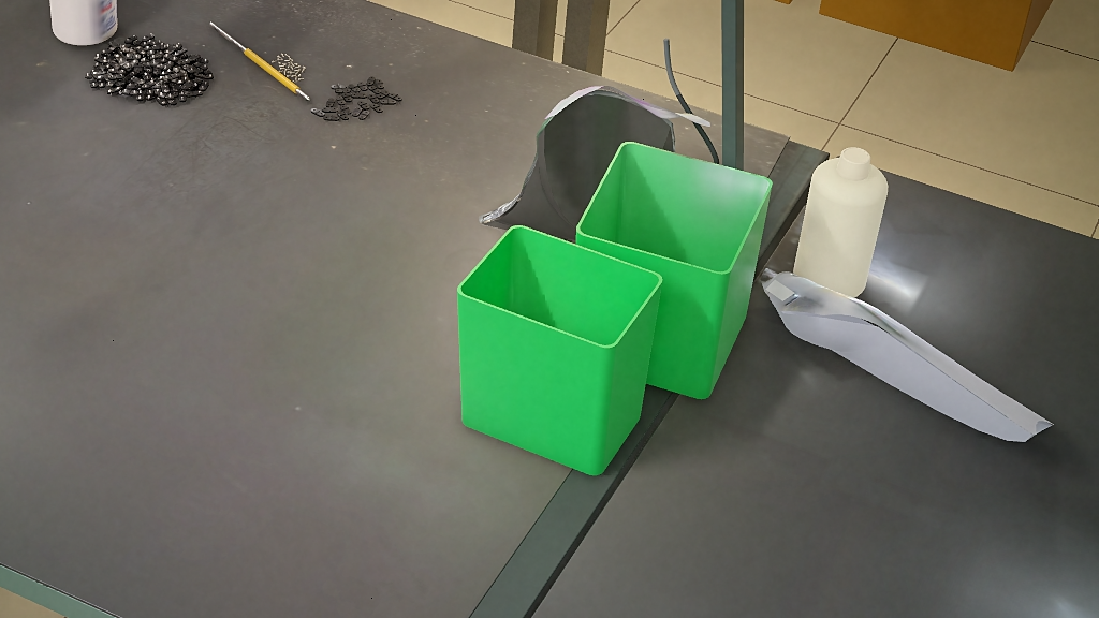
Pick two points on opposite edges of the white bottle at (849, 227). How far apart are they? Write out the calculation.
Real size: about 9.4 cm
Edges: (804, 217), (877, 234)
Apparent size = sqrt((877 - 804)^2 + (234 - 217)^2) = 75 px
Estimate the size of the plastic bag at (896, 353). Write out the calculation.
Real size: about 39.4 cm
Edges: (762, 283), (1042, 430)
Apparent size = sqrt((1042 - 762)^2 + (430 - 283)^2) = 316 px
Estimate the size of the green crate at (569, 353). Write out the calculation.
Real size: about 23.9 cm
Edges: (515, 446), (585, 247)
Apparent size = sqrt((585 - 515)^2 + (446 - 247)^2) = 211 px
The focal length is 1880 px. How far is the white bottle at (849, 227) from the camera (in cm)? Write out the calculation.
Distance from the camera = focal length * real size / apparent size = 1880 * 9.4 / 75 = 235.6 cm
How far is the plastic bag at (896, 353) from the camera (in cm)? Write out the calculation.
Distance from the camera = focal length * real size / apparent size = 1880 * 39.4 / 316 = 234.4 cm
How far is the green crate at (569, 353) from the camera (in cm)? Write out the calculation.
Distance from the camera = focal length * real size / apparent size = 1880 * 23.9 / 211 = 212.9 cm
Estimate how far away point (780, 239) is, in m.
2.544
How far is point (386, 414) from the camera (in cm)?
217.4
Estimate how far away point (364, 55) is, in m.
2.768
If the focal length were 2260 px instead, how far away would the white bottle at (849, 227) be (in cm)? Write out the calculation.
Distance from the camera = focal length * real size / apparent size = 2260 * 9.4 / 75 = 283.3 cm
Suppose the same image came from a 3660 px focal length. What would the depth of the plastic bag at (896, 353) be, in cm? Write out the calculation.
Distance from the camera = focal length * real size / apparent size = 3660 * 39.4 / 316 = 456.3 cm
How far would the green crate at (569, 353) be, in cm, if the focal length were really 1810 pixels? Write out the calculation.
Distance from the camera = focal length * real size / apparent size = 1810 * 23.9 / 211 = 205.0 cm
